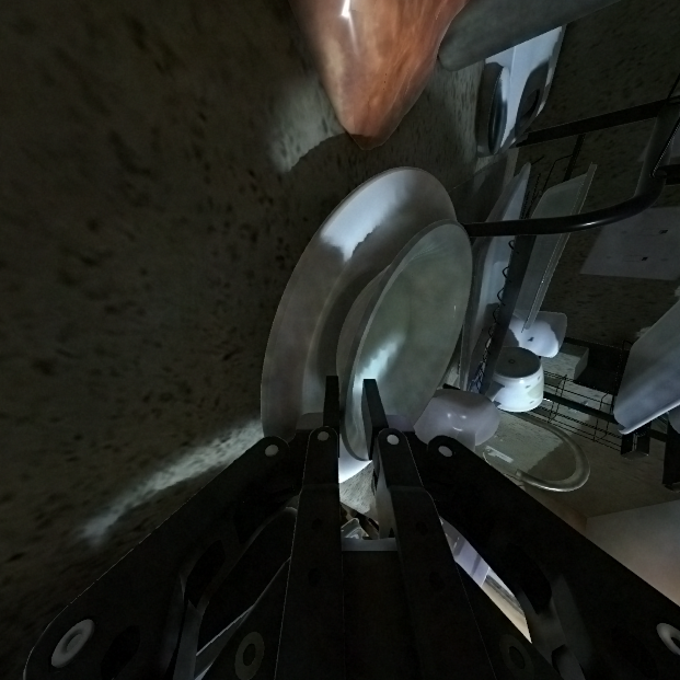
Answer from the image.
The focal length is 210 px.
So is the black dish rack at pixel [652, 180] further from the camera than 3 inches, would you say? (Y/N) Y.
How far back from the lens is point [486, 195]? 12.1 inches.
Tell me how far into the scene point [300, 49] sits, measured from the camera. 3.5 inches.
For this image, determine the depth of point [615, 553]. 30.3 inches.
